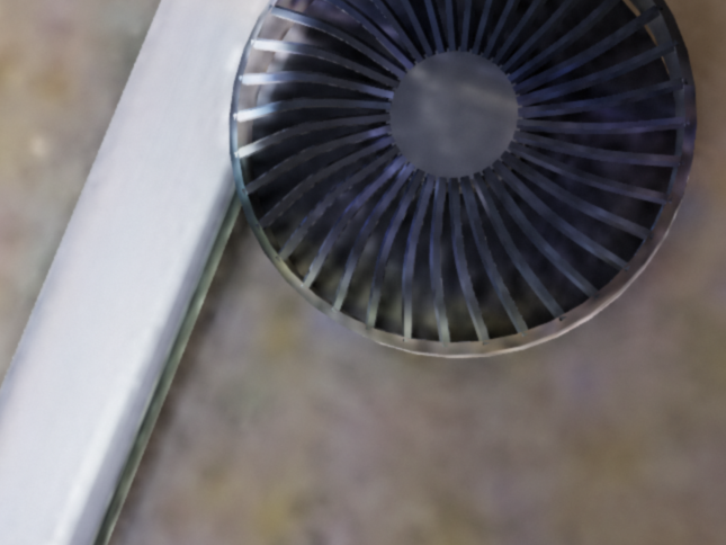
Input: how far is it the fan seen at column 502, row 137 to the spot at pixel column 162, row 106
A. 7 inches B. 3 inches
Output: A
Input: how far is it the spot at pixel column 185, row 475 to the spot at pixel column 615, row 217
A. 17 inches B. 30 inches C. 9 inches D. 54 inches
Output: C
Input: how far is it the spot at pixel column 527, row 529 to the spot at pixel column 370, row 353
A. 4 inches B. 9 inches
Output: A
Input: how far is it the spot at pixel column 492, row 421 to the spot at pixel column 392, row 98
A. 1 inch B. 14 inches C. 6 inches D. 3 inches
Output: C
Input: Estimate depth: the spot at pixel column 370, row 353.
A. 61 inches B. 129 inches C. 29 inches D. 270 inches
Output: C
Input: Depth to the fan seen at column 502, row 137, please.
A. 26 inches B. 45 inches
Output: A
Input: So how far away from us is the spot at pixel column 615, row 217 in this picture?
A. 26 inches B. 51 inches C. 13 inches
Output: A
